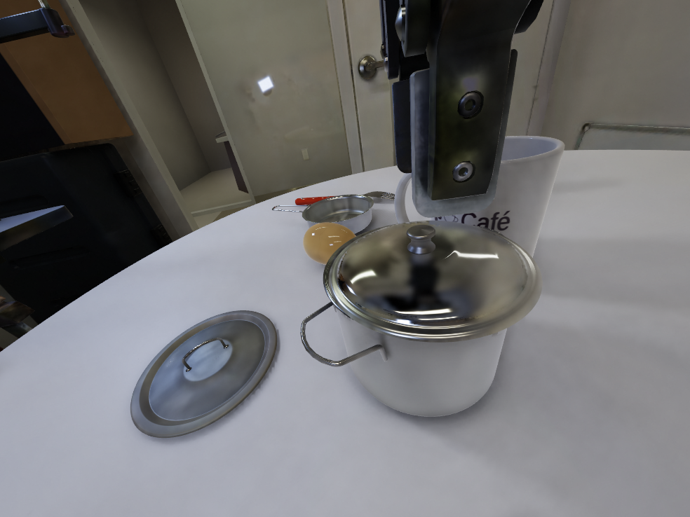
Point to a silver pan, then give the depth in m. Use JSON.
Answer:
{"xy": [329, 208], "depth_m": 0.379}

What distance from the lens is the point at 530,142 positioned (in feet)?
0.624

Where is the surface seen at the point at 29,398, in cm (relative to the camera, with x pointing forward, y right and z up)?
(18.0, -23.7, -10.4)

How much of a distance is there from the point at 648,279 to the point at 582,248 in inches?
1.90

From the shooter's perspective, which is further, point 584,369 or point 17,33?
point 17,33

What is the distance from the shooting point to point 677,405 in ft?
0.383

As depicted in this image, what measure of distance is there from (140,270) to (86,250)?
40.90 inches

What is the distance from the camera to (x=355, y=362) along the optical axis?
0.435ft

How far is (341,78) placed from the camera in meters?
1.153

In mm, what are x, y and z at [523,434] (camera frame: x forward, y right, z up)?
(116, 83, -82)

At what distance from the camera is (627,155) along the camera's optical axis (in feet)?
1.273

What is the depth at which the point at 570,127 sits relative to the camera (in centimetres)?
124.1

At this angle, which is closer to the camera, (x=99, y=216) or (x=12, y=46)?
(x=12, y=46)

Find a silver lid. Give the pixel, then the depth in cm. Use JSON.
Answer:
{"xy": [446, 279], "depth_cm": 9.6}

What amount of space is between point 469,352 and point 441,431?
5.3cm

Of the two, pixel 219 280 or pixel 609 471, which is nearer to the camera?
pixel 609 471

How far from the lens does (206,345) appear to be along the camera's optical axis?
0.627 feet

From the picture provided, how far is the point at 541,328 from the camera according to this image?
16.1 centimetres

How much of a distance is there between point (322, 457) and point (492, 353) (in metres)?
0.095
